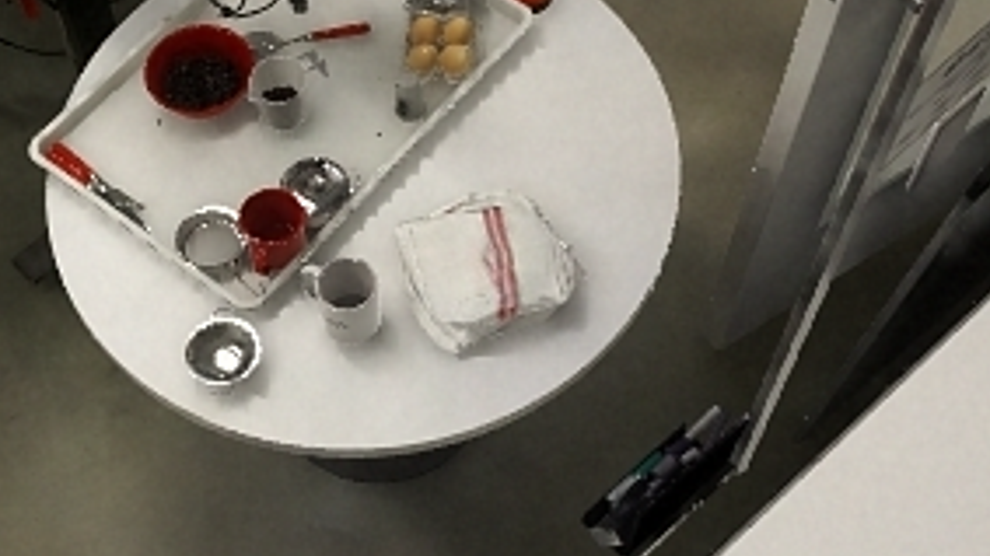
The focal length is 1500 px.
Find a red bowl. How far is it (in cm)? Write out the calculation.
Pixel: (211, 43)
Opposite edges: (143, 71), (251, 71)
Size in pixels = 251 − 143 = 108 px
Actual size ≈ 15.9 cm
Depth = focal length × actual size / size in pixels = 1500 × 15.9 / 108 = 220.8 cm
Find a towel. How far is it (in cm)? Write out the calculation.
Pixel: (474, 271)
Opposite edges: (423, 283), (555, 241)
Size in pixels = √((555 − 423)² + (283 − 241)²) = 139 px
Actual size ≈ 18.5 cm
Depth = focal length × actual size / size in pixels = 1500 × 18.5 / 139 = 199.6 cm
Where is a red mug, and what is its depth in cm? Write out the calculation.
Pixel: (271, 236)
Opposite edges: (261, 189), (290, 265)
Size in pixels = √((290 − 261)² + (265 − 189)²) = 81 px
Actual size ≈ 11.1 cm
Depth = focal length × actual size / size in pixels = 1500 × 11.1 / 81 = 205.6 cm
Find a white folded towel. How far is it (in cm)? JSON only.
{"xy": [460, 337], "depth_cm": 199.0}
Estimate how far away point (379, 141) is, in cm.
217.2
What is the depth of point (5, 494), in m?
2.785
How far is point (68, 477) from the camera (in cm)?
278.9
